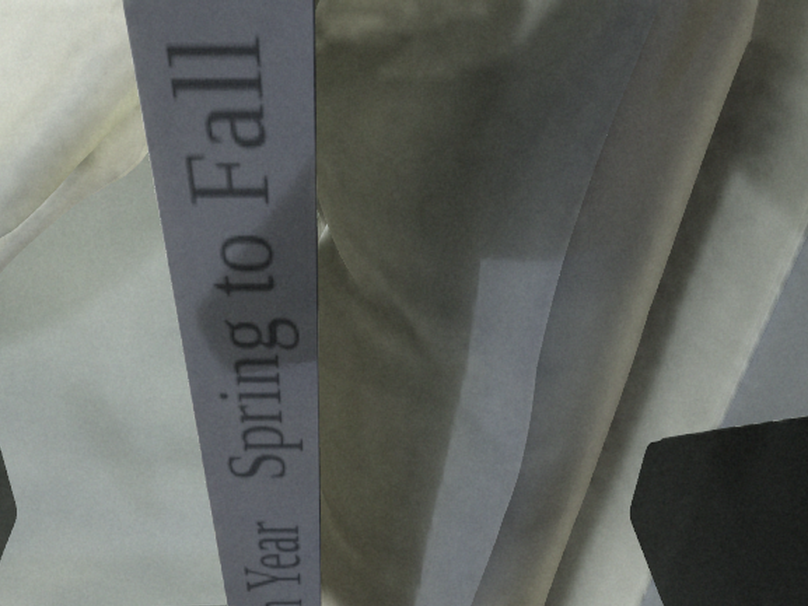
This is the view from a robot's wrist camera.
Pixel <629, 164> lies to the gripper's right.
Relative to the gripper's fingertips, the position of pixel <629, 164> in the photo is higher.
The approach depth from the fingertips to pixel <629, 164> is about 29 millimeters.
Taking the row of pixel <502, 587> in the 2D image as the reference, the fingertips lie above it.
